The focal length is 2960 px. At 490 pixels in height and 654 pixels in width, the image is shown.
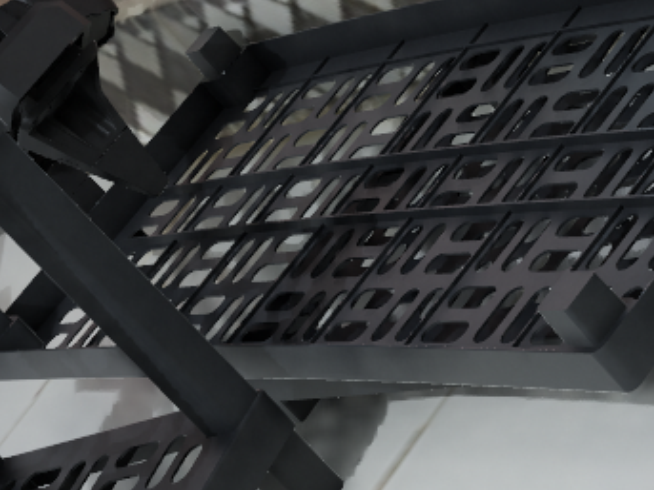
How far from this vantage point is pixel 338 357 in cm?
116.7

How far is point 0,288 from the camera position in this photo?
174.7 cm

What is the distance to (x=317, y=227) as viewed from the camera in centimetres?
132.6

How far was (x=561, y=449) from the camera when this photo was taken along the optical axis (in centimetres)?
111.5

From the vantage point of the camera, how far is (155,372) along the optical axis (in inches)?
46.77

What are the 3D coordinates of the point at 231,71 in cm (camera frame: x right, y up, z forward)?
(-5.0, 9.0, 154.0)

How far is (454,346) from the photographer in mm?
1131

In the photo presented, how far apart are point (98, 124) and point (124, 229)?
90mm

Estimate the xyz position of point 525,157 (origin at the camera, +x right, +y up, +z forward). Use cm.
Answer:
(8.1, 3.6, 122.3)

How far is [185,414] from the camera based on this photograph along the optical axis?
120.1 centimetres

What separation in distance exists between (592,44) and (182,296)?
243 mm

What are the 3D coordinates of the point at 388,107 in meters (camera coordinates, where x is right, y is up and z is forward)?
(0.028, 0.064, 1.378)

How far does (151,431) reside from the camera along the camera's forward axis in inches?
49.29

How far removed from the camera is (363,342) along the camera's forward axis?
1.196 metres
